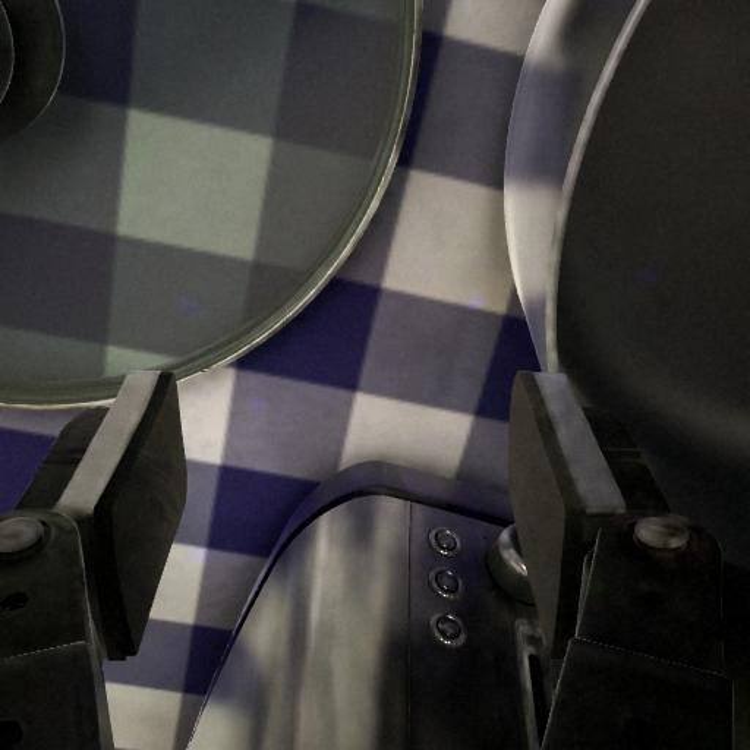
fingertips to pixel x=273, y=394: 0.181 m
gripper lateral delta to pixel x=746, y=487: right: 0.131 m
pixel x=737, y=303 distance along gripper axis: 0.157 m
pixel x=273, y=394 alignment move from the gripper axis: left: 0.032 m / down: 0.080 m
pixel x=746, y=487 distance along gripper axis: 0.139 m
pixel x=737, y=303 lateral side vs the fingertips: right
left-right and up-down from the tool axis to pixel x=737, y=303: right: 0.124 m / down: 0.045 m
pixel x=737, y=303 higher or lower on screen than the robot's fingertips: higher
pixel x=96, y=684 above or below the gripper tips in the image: below
